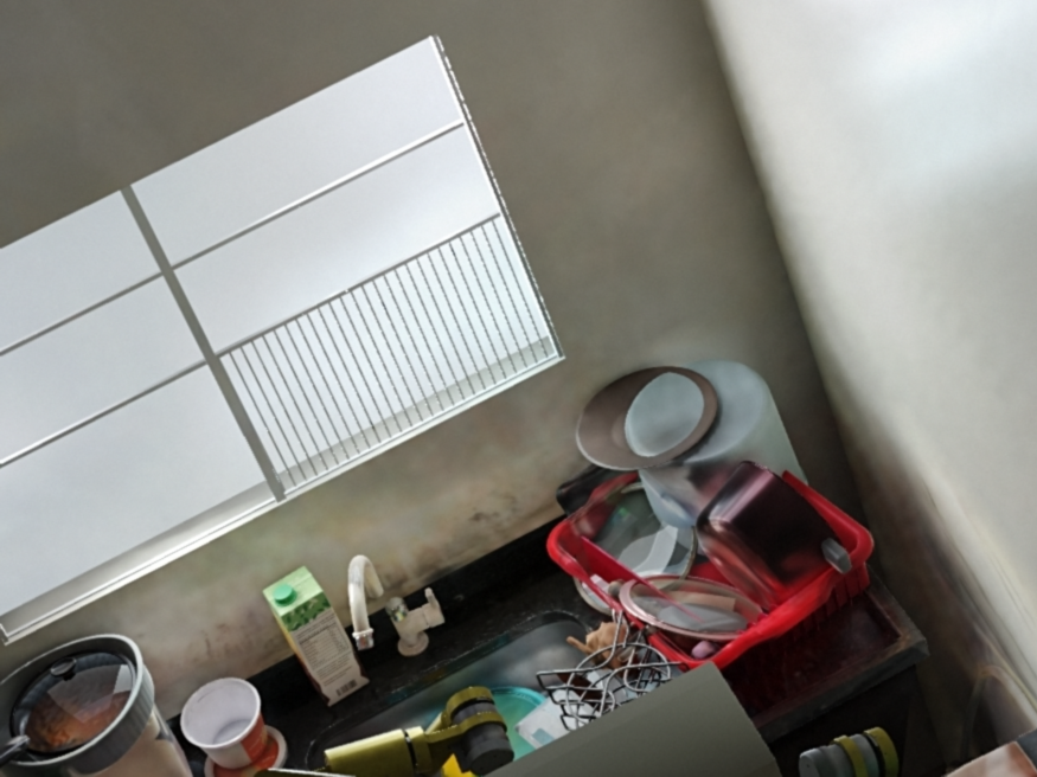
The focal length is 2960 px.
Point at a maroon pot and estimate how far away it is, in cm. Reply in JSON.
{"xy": [780, 558], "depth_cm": 416.8}
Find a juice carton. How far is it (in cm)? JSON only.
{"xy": [312, 618], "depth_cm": 435.9}
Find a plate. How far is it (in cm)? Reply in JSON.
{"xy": [597, 434], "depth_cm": 440.2}
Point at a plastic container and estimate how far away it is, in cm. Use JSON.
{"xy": [219, 727], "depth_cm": 446.6}
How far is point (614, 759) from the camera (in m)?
2.52
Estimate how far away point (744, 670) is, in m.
4.19
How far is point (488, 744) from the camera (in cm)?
385.5
